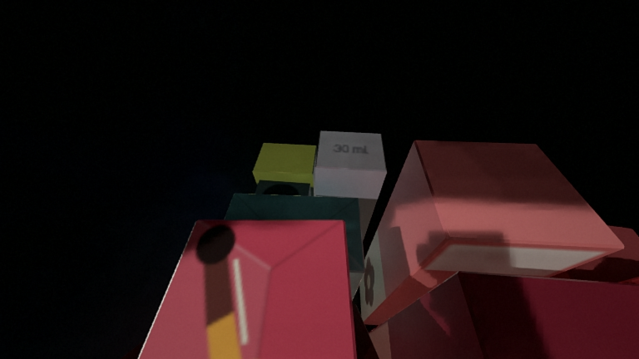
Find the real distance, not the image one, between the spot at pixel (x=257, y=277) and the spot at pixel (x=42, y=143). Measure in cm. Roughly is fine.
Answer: About 10 cm.
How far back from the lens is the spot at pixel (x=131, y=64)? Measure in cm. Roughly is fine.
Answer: About 12 cm.
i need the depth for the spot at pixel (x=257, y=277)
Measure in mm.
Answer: About 62 mm.
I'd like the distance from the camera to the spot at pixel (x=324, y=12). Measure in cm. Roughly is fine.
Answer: About 22 cm.
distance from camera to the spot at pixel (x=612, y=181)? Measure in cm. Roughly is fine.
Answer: About 24 cm.
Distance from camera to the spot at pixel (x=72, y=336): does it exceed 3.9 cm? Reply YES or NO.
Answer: YES.
